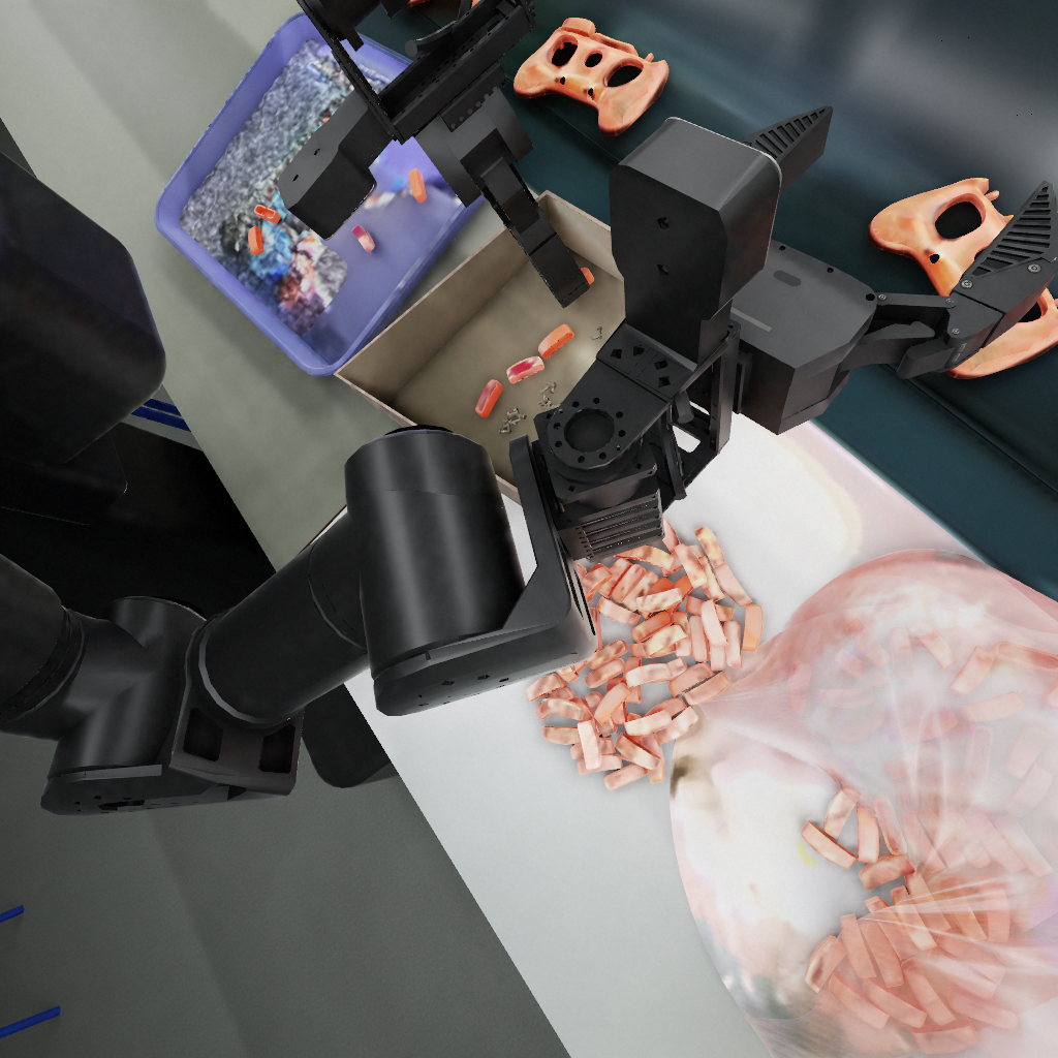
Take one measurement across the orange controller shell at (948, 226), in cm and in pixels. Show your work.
Actual span ≈ 6.2 cm
Endpoints: (911, 196), (978, 251)
Span in the image = √((978 − 911)² + (251 − 196)²) = 87 px
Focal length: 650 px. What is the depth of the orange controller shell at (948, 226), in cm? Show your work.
Distance from the camera = focal length × actual span / span in the image = 650 × 6.2 / 87 = 46.3 cm
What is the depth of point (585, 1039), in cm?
45.1
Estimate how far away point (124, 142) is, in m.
0.904
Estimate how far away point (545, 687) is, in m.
0.502
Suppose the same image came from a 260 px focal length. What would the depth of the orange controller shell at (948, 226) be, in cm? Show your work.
Distance from the camera = focal length × actual span / span in the image = 260 × 6.2 / 87 = 18.5 cm
